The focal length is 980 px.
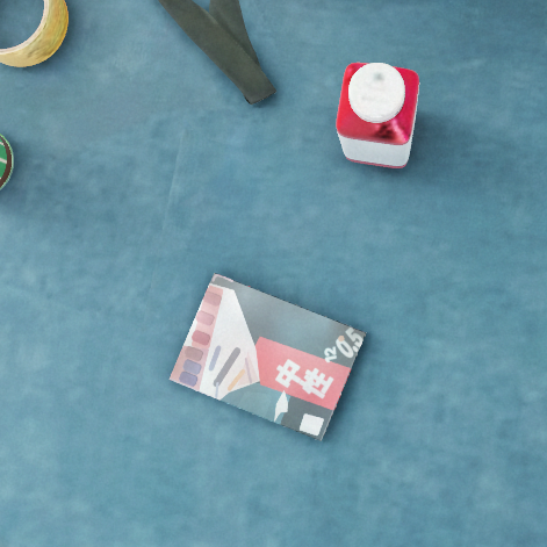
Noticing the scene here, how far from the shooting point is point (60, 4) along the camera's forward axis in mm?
889

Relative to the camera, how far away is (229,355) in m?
0.861

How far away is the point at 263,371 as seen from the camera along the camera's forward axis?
0.857 meters

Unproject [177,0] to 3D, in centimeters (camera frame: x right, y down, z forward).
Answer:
(-8.9, -25.1, 88.7)

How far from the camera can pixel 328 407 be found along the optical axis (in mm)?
850

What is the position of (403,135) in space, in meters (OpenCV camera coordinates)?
(0.096, -0.102, 0.716)

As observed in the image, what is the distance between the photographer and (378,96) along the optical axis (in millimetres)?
683

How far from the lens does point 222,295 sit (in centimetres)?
86.4

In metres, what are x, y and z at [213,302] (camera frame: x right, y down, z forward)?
(-0.054, 0.026, 0.864)

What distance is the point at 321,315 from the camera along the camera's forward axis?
2.799 feet

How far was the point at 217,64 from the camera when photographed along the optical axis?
34.39 inches

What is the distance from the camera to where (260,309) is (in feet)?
2.819

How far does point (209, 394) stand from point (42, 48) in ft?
1.144
